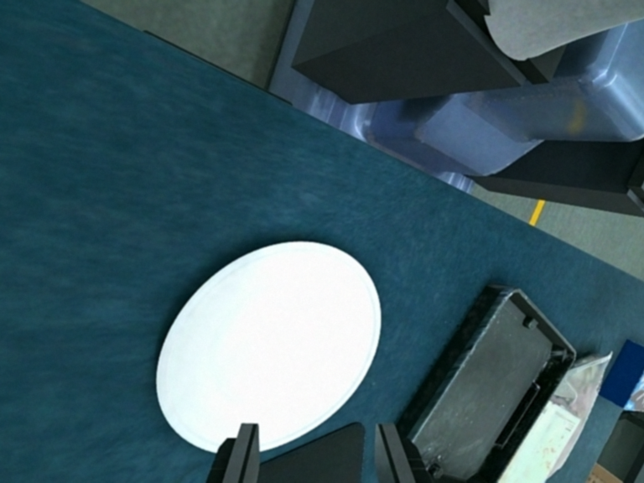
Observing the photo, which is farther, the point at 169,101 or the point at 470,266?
the point at 470,266

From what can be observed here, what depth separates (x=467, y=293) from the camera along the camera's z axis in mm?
439

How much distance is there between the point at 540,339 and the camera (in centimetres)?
56.8

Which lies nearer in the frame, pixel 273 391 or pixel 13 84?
pixel 13 84

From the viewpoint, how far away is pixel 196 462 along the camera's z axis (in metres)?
0.308

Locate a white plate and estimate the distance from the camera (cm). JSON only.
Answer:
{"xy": [306, 329], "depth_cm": 32.6}

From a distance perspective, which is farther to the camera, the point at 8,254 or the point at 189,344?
the point at 189,344

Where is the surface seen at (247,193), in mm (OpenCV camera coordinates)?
(-58, -37, 261)

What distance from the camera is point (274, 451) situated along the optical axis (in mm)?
352

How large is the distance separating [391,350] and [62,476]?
12.50 inches

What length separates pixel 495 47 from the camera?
13.66 inches

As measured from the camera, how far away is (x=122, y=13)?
0.744 meters

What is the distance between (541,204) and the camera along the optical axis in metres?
1.770

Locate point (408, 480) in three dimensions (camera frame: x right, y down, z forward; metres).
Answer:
(0.028, 0.078, 0.111)

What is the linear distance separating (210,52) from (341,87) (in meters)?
0.461

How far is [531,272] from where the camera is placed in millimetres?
500

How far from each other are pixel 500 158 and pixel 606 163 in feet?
0.547

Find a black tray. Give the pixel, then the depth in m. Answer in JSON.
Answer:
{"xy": [499, 409], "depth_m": 0.568}

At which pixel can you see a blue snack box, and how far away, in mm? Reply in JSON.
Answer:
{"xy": [625, 387], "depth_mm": 756}

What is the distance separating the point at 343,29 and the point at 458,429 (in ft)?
1.966
